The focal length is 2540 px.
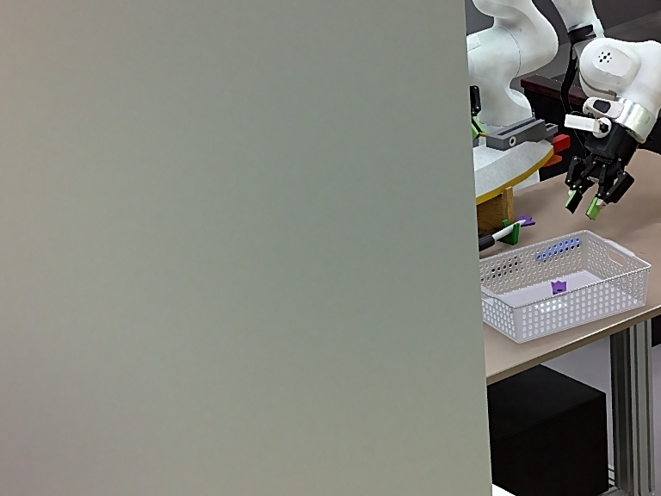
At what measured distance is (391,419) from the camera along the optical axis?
2.78 meters

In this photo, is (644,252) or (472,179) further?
(644,252)

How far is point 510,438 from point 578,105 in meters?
1.41

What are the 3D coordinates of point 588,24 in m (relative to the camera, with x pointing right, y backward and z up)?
(0.492, -4.856, 0.427)

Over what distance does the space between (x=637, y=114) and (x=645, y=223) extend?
0.731ft

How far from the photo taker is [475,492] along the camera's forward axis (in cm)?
289.8

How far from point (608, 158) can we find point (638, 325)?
58.8 cm

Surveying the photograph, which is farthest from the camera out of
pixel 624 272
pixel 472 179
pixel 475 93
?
pixel 475 93

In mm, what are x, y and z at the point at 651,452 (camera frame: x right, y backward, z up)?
(672, -5318, -428)

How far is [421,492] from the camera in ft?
9.32

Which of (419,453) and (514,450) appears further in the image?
(514,450)

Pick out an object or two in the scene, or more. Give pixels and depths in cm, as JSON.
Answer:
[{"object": "white plastic basket", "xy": [505, 306], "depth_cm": 434.0}]

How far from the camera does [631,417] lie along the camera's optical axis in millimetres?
5252

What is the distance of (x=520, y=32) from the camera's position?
5.08 metres

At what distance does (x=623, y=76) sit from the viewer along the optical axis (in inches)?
185.30

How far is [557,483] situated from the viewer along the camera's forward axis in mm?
5241

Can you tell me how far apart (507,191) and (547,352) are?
524 mm

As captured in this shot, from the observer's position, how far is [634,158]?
5112 mm
